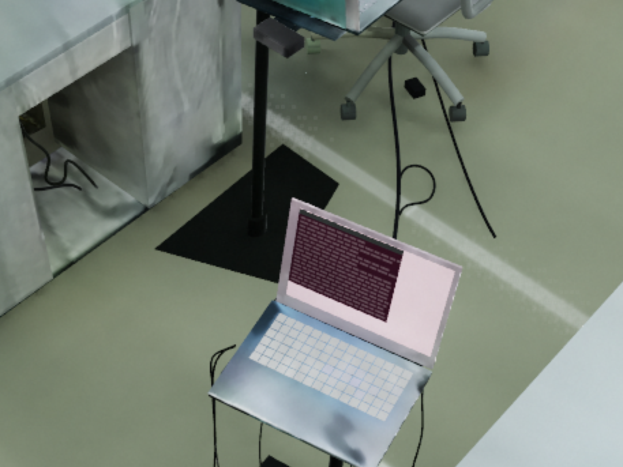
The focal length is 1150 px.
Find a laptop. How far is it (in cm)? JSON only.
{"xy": [363, 270], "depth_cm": 195.8}
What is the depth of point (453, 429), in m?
3.062
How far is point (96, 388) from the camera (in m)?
3.138
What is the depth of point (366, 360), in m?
2.031
